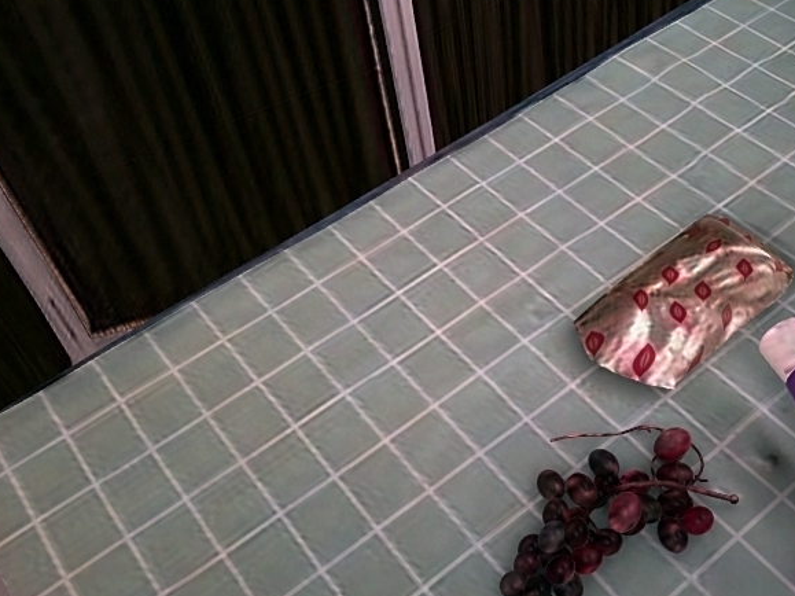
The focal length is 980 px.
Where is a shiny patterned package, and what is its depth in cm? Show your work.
Location: (670, 337)
Endpoints: (644, 259), (719, 346)
Size in pixels = sqrt((719 - 644)^2 + (346 - 259)^2) = 115 px
Actual size ≈ 8.2 cm
Distance = focal length * actual size / size in pixels = 980 * 8.2 / 115 = 69.9 cm
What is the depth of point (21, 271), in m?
1.242
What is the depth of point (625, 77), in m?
0.884
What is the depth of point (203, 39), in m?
1.115
